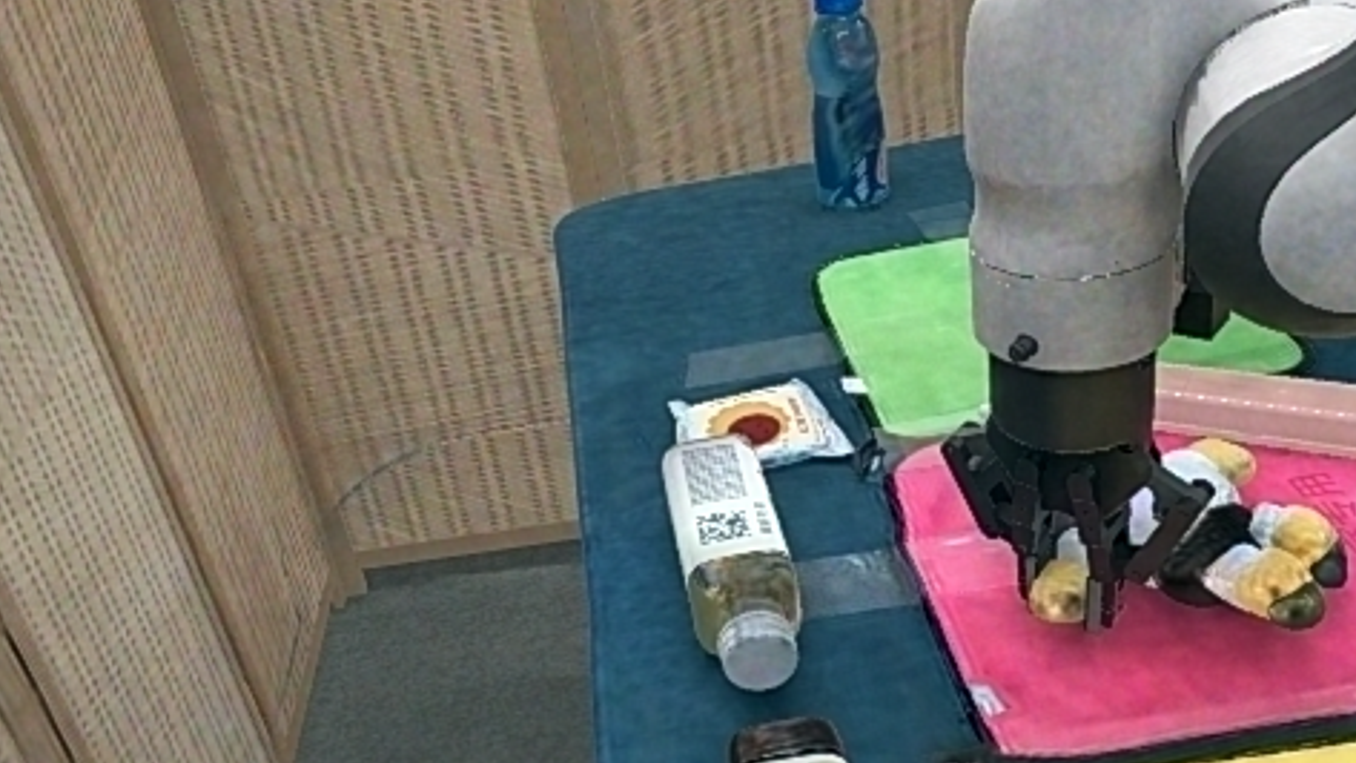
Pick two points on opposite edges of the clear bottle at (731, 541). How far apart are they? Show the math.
True size ≈ 5.9 cm
Edges: (679, 553), (782, 531)
Apparent size = √((782 - 679)² + (553 - 531)²) = 105 px
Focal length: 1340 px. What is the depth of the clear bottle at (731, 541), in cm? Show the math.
Distance = focal length × true size / apparent size = 1340 × 5.9 / 105 = 75.3 cm
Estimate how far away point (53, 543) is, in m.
1.015
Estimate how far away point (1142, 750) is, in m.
0.643
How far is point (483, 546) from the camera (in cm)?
206.4
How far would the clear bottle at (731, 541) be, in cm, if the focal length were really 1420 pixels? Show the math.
Distance = focal length × true size / apparent size = 1420 × 5.9 / 105 = 79.8 cm
